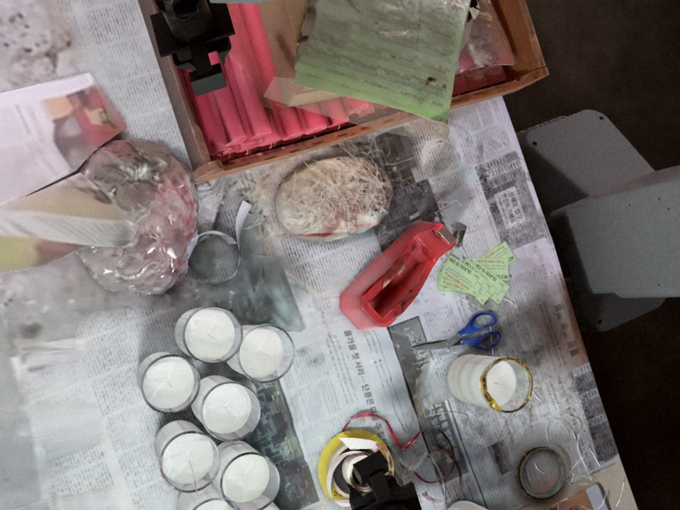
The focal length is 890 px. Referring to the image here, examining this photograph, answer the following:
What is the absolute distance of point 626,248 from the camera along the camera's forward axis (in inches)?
58.20

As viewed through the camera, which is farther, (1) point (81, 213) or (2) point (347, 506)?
(2) point (347, 506)

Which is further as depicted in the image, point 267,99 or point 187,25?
point 267,99

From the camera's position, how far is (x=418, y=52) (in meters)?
1.21

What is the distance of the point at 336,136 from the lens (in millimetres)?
1354

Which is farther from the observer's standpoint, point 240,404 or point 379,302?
point 379,302

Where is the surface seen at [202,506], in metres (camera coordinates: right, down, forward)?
(-0.189, 0.346, 1.225)

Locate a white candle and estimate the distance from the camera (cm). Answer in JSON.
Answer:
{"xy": [217, 328], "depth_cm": 124.4}

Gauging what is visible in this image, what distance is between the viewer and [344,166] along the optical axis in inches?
54.62

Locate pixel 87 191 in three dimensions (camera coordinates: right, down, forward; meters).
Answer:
(-0.361, -0.091, 1.268)

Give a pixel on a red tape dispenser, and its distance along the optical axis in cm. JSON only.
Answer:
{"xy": [389, 276], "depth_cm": 132.6}

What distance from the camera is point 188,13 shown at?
3.564 ft

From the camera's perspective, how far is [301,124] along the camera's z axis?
1.31m

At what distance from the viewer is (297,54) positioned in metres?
1.16

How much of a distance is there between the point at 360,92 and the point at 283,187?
0.24m

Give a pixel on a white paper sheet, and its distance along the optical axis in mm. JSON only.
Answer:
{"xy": [15, 150], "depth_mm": 1278}

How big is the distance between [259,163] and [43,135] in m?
0.32

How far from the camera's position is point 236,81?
1255 millimetres

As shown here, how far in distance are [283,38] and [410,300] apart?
0.42 metres

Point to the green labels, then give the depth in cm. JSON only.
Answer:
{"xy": [457, 270], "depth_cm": 145.8}

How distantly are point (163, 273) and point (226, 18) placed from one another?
0.38 meters
